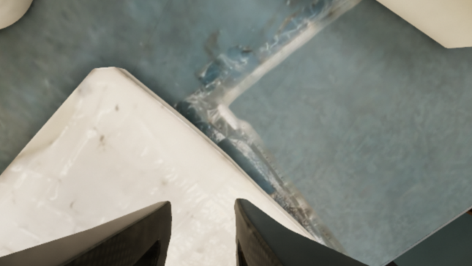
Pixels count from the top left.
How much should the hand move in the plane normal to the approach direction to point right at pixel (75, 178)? Left by 100 mm and down by 12 mm
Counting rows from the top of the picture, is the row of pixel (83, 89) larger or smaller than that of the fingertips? Smaller
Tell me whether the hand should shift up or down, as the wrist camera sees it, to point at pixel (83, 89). Up
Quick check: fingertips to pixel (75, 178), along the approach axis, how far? Around 57 mm
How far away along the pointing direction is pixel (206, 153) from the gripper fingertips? Around 63 mm
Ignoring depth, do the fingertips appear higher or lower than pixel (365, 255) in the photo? Higher
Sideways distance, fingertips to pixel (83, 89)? Left by 85 mm
